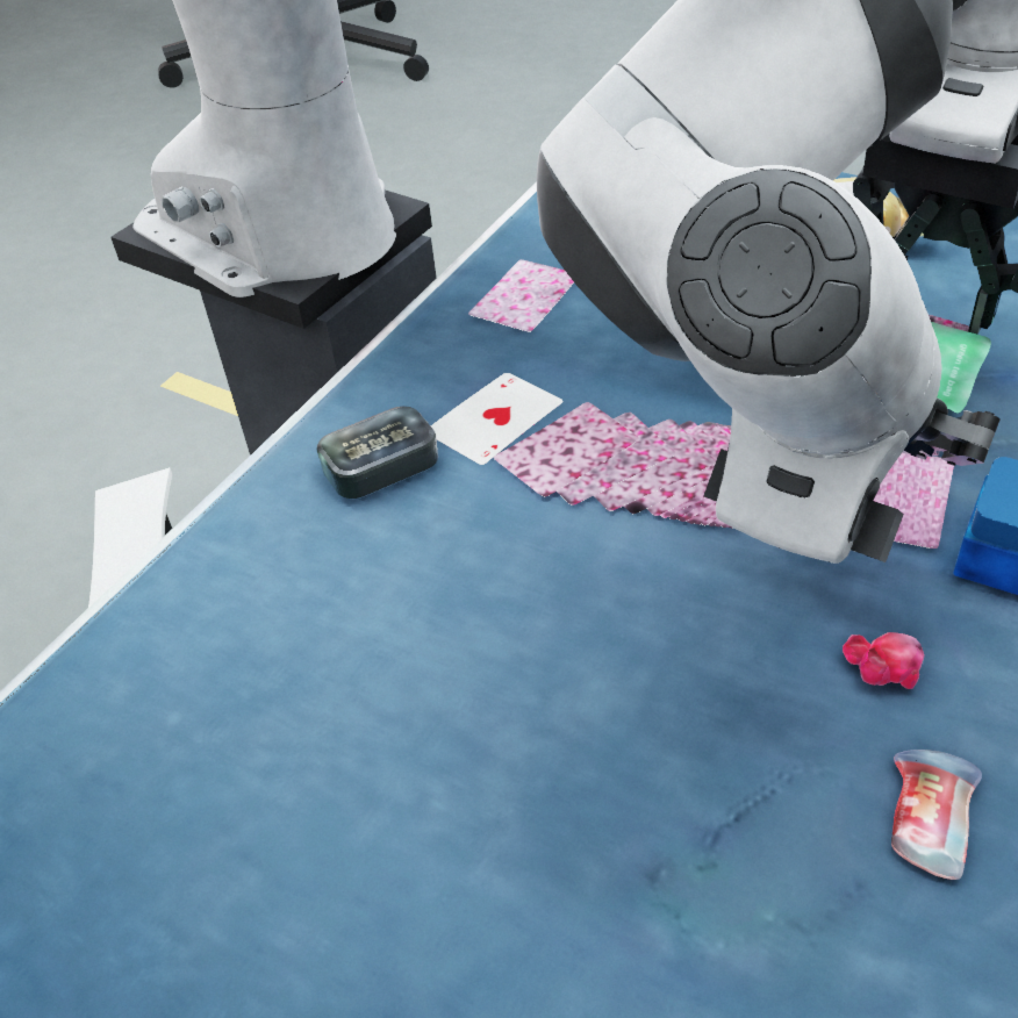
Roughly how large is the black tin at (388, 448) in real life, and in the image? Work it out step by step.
Physical span ≈ 7.8 cm
Edge pixels: (324, 474), (434, 430)
Apparent span = √((434 - 324)² + (474 - 430)²) = 118 px
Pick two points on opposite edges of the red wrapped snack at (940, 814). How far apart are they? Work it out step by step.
Physical span ≈ 3.5 cm
Edge pixels: (897, 806), (967, 819)
Apparent span = √((967 - 897)² + (819 - 806)²) = 71 px
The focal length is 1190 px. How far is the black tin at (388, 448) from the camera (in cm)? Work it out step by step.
Depth = focal length · physical span / apparent span = 1190 · 7.8 / 118 = 78.7 cm
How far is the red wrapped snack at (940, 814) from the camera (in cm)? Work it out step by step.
Depth = focal length · physical span / apparent span = 1190 · 3.5 / 71 = 58.7 cm
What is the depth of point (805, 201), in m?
0.393
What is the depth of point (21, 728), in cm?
66.1
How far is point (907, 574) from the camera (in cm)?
72.8
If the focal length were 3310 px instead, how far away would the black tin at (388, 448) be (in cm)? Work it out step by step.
Depth = focal length · physical span / apparent span = 3310 · 7.8 / 118 = 218.8 cm
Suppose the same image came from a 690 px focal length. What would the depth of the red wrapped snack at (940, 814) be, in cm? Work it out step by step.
Depth = focal length · physical span / apparent span = 690 · 3.5 / 71 = 34.0 cm
